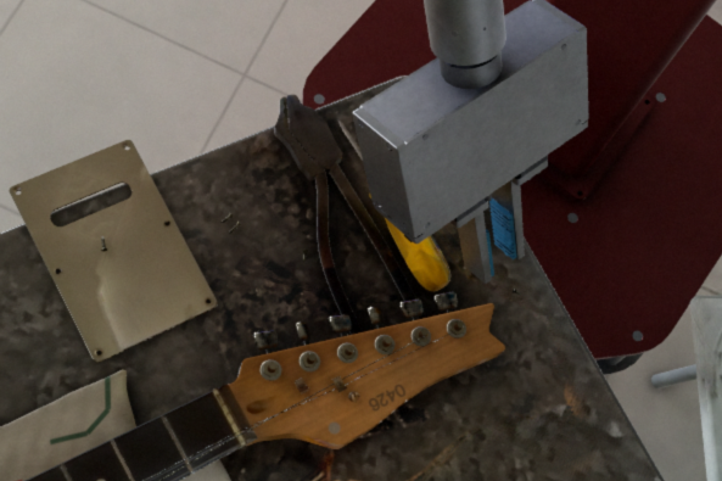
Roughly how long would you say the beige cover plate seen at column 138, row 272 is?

139 millimeters

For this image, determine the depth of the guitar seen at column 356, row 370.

810 millimeters

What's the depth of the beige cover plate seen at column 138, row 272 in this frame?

842 millimeters

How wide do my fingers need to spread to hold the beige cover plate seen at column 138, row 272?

90 millimeters

